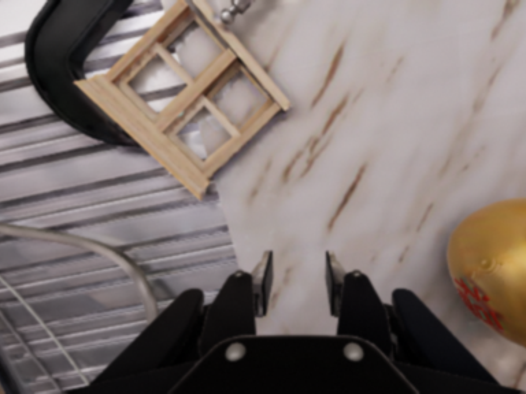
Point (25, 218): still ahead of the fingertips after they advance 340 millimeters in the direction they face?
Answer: no
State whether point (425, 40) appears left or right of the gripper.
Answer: right
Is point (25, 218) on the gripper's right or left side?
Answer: left
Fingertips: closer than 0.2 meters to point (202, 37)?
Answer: no
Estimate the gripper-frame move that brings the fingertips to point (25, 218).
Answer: 0.329 meters to the left, then 0.018 meters down, then 0.151 meters forward
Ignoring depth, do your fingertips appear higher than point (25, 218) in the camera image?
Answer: no
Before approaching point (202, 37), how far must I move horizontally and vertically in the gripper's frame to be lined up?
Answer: 0.101 meters to the left, then 0.176 meters up
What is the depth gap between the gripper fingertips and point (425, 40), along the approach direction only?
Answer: 0.151 meters
